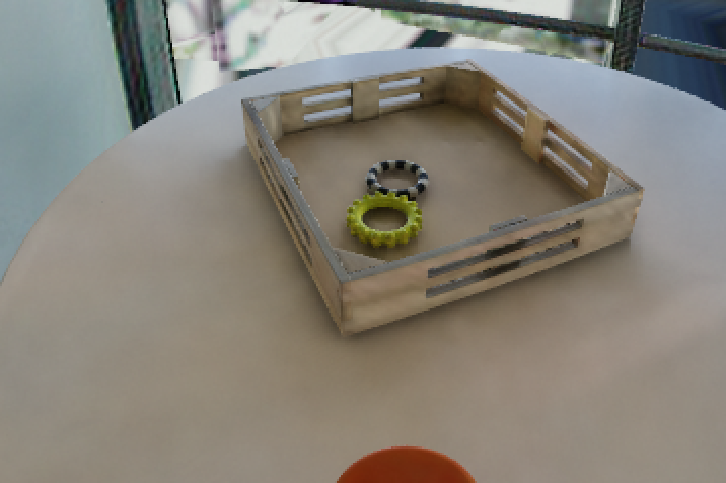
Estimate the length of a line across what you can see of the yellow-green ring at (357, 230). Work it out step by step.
Actual size ~ 6.4 cm
Opposite edges: (347, 219), (421, 219)
Size in pixels = 421 - 347 = 74 px
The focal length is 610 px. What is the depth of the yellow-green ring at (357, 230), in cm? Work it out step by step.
Distance = focal length * actual size / size in pixels = 610 * 6.4 / 74 = 52.8 cm
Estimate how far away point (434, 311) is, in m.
0.452
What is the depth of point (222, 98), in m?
0.753
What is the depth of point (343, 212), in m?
0.548
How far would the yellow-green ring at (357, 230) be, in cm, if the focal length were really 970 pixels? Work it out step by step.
Distance = focal length * actual size / size in pixels = 970 * 6.4 / 74 = 83.9 cm
